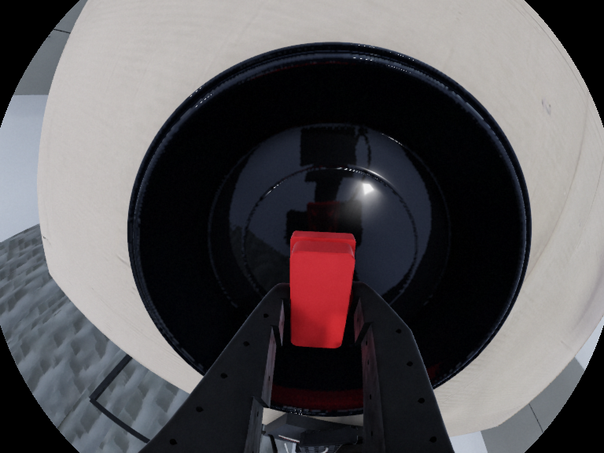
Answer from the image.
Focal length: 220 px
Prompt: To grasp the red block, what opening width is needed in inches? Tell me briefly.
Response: Best guess: 0.7 inches.

